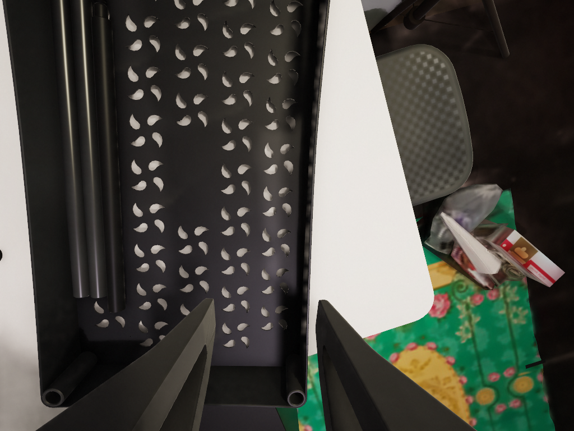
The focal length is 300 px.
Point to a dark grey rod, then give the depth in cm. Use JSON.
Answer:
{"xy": [95, 221], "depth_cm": 23.0}

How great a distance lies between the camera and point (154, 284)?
0.833 ft

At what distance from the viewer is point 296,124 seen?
0.24 meters

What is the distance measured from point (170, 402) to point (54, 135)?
229 millimetres

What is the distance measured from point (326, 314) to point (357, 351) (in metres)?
0.02

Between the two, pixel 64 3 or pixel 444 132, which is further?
pixel 444 132

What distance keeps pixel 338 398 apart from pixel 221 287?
18.2 centimetres

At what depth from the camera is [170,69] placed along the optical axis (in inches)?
8.87

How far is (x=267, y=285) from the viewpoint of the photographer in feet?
0.85

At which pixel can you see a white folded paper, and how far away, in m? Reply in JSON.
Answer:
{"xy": [487, 265], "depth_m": 0.888}

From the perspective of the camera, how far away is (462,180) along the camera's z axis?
52.4 cm

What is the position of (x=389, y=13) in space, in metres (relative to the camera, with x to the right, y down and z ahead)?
(0.260, -0.514, 0.775)

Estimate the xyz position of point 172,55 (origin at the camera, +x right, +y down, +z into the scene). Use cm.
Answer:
(-8.4, -11.7, 22.4)

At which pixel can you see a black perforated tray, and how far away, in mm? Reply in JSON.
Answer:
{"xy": [84, 353], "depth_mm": 259}

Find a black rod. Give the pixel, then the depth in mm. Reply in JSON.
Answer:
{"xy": [111, 238], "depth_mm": 233}

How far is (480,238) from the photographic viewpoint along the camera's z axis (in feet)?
2.90

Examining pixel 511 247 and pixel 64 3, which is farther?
pixel 511 247

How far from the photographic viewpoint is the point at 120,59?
222 millimetres

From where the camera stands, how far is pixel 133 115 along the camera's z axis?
0.754ft

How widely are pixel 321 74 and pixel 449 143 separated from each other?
410 millimetres

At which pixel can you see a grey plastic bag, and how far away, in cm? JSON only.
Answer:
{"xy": [482, 201], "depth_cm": 80.2}

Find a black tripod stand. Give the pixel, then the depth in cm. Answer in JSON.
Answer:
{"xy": [419, 13], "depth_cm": 73.3}
